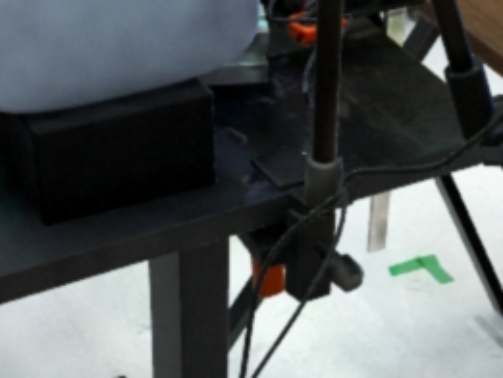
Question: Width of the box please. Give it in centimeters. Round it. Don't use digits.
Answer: Seven centimetres.

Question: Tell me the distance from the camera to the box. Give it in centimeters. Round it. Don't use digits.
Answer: Seventy-eight centimetres.

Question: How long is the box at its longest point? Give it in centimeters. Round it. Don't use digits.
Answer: Thirteen centimetres.

